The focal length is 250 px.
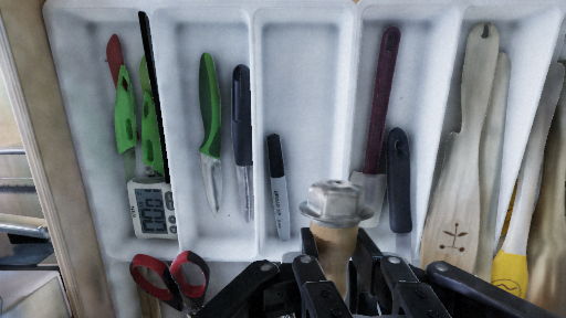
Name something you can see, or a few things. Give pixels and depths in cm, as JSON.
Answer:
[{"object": "maroon handled spatula", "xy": [386, 73], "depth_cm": 27.5}, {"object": "wooden spatula", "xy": [460, 173], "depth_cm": 28.0}, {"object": "black handled utensil", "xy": [400, 170], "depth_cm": 29.0}, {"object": "wooden spoon", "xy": [492, 171], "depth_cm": 28.3}]

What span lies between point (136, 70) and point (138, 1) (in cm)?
7.8

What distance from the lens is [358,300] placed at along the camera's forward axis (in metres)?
0.362

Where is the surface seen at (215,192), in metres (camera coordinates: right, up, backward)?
(-0.087, -0.043, -0.319)

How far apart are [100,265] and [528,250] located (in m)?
0.506

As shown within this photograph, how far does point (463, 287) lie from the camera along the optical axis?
9.9cm

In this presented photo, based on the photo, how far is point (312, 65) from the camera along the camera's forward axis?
279 mm

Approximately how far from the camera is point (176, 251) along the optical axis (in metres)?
0.312

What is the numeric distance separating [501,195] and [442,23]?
203 mm

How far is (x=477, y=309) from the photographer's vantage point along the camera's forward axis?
3.99 inches

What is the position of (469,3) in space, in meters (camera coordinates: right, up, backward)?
(0.168, 0.140, -0.226)

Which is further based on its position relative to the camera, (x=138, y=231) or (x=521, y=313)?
(x=138, y=231)

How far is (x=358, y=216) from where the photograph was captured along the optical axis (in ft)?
0.449

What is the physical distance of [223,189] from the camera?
32.2cm

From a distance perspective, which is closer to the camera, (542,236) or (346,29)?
(346,29)

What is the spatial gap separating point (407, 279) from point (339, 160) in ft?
0.582

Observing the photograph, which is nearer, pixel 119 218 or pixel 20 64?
pixel 20 64

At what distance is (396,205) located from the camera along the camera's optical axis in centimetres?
29.3
